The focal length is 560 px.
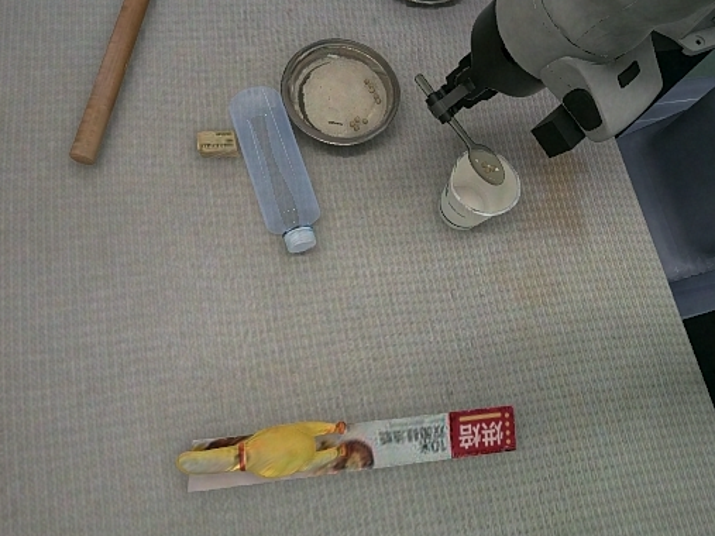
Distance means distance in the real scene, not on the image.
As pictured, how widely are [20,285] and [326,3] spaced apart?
18.82 inches

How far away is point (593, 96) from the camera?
35.7cm

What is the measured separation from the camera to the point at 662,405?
0.609 meters

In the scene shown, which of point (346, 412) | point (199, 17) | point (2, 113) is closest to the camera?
point (346, 412)

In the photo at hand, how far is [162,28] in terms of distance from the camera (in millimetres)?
674

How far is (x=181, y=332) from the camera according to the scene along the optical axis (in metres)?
0.577

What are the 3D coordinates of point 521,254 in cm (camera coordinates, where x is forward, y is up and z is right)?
(64.2, 1.5, 18.9)

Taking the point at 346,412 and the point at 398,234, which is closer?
the point at 346,412

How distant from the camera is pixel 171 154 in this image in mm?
630

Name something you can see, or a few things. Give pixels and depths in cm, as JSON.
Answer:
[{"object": "brown rod", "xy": [86, 133], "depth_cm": 60.0}, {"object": "translucent blue bottle", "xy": [265, 138], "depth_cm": 58.4}, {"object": "steel bowl", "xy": [353, 54], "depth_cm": 65.6}, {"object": "yellow rubber chicken", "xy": [298, 446], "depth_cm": 49.6}, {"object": "small tan block", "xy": [226, 145], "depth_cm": 62.4}, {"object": "smoky clear spoon", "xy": [475, 157], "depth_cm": 55.9}]

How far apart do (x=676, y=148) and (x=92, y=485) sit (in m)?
0.853

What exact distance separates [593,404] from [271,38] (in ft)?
1.845

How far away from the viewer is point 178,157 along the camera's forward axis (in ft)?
2.068

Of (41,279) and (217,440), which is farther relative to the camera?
(41,279)

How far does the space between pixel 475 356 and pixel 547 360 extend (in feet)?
0.267

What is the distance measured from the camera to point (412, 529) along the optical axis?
0.546 metres

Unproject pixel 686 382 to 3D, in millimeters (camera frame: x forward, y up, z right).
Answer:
(619, -129, 369)

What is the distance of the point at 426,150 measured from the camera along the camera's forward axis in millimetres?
667
